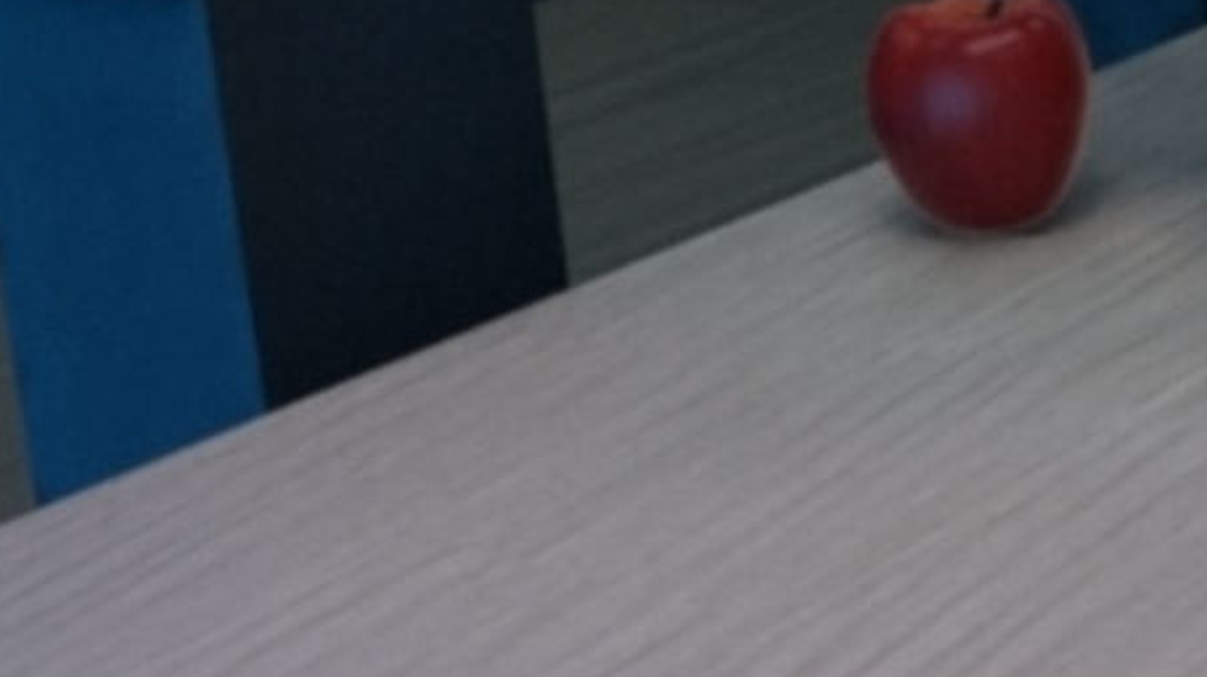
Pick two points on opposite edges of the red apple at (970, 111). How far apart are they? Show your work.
True size: about 7.3 cm
Edge pixels: (868, 111), (1090, 111)
Size in pixels = 1090 - 868 = 222 px
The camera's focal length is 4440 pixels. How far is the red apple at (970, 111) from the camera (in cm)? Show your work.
Distance from the camera = focal length * true size / size in pixels = 4440 * 7.3 / 222 = 146.0 cm
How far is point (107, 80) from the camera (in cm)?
148.0
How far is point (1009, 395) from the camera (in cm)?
132.0
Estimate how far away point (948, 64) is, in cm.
144.5
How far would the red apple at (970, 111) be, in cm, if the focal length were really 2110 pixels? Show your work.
Distance from the camera = focal length * true size / size in pixels = 2110 * 7.3 / 222 = 69.4 cm
